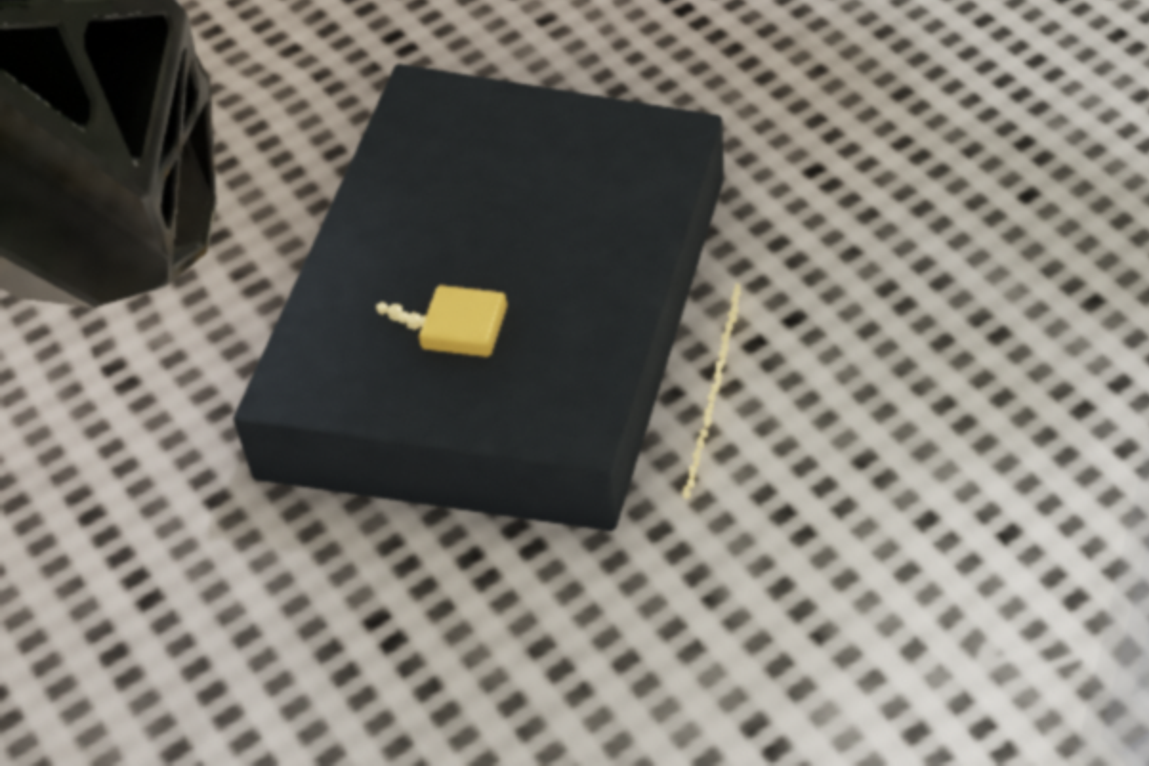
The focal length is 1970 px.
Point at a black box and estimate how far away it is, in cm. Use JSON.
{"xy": [499, 384], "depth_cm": 23.4}
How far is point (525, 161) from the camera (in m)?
0.26
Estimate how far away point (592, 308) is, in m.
0.24
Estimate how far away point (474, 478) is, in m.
0.23
